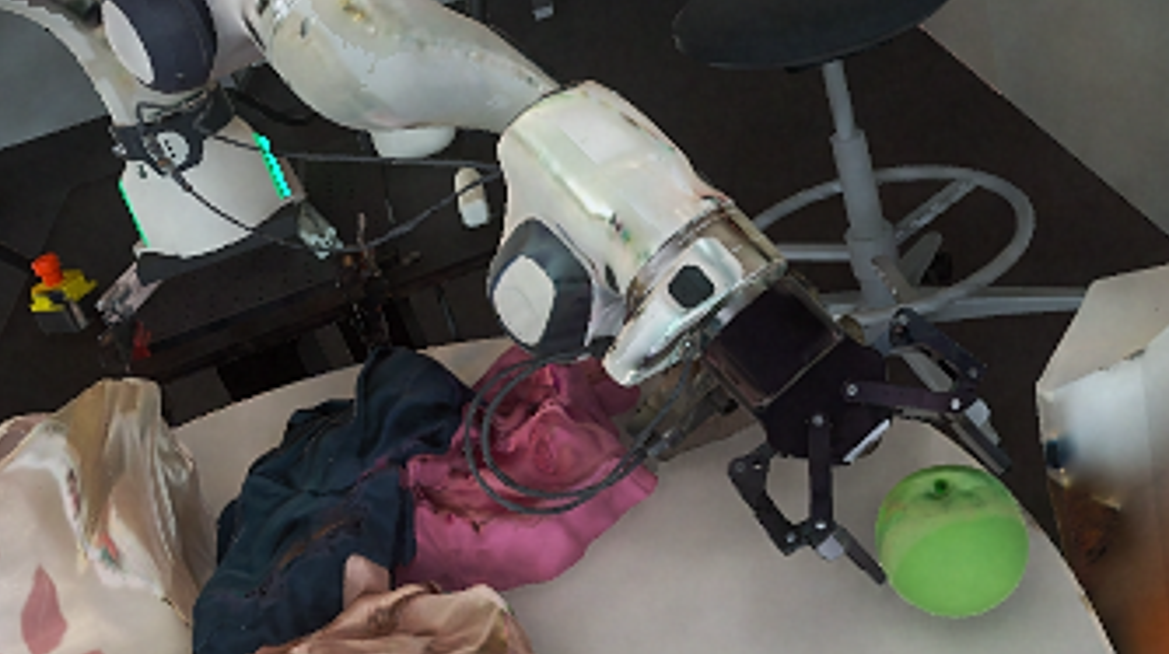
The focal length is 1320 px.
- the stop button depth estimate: 138.1 centimetres.
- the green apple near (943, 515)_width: 7.8 centimetres.
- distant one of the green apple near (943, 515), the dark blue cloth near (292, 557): The dark blue cloth.
